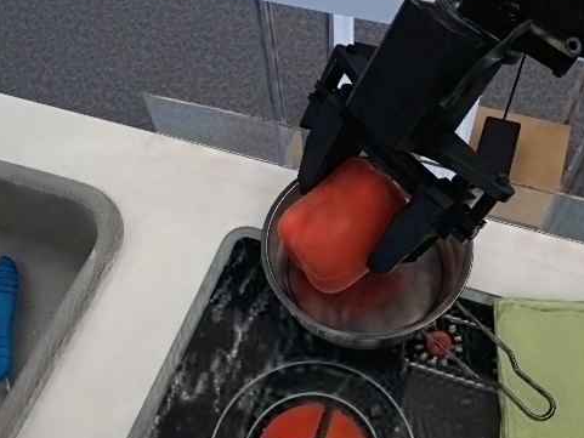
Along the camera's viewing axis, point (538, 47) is 0.22 m out.
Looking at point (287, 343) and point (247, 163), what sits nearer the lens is point (287, 343).
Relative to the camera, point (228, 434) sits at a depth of 0.28 m.
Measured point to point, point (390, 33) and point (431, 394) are 0.16 m apart.
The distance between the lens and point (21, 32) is 1.46 m.
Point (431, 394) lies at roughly 0.28 m from the camera.
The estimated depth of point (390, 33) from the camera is 0.22 m.
